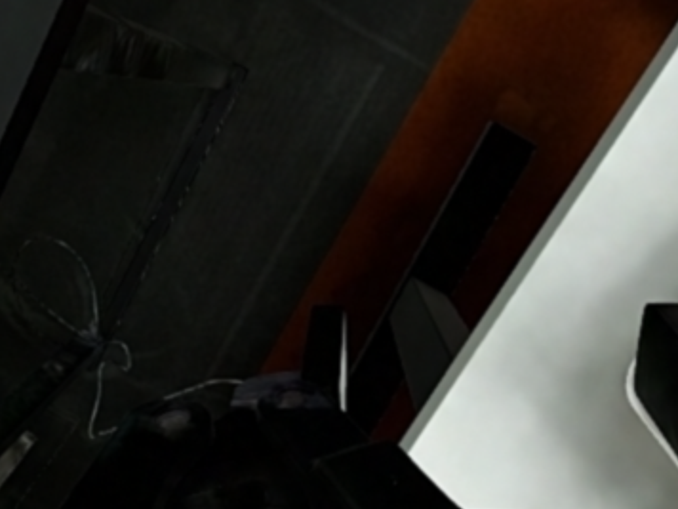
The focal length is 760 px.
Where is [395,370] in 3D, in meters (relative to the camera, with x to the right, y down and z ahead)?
(0.082, 0.172, 1.125)

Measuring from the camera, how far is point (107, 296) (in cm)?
111.6

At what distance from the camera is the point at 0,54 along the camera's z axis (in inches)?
14.21

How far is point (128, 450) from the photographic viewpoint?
10.8cm

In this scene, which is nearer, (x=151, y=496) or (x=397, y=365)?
(x=151, y=496)

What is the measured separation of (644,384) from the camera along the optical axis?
161mm

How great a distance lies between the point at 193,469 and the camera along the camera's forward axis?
0.113 metres

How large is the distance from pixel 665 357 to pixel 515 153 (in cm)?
94.8

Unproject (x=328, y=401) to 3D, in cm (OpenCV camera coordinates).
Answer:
(-0.2, 2.3, 11.9)

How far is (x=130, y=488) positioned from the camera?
0.100 meters

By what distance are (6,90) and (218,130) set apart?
718 millimetres

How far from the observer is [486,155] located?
1068mm

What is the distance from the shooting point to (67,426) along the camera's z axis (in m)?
1.152

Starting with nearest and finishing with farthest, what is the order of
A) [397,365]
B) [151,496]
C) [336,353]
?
[151,496], [336,353], [397,365]

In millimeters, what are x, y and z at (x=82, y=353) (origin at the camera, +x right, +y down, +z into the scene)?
(-349, 135, 1020)

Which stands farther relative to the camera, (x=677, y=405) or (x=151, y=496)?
(x=677, y=405)

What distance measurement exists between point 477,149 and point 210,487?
0.998m

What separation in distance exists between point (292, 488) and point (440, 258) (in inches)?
38.86

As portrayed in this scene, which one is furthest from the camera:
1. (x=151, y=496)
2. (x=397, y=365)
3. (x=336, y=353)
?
(x=397, y=365)

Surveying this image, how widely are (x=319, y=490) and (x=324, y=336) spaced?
0.051 meters

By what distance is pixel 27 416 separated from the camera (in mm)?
821
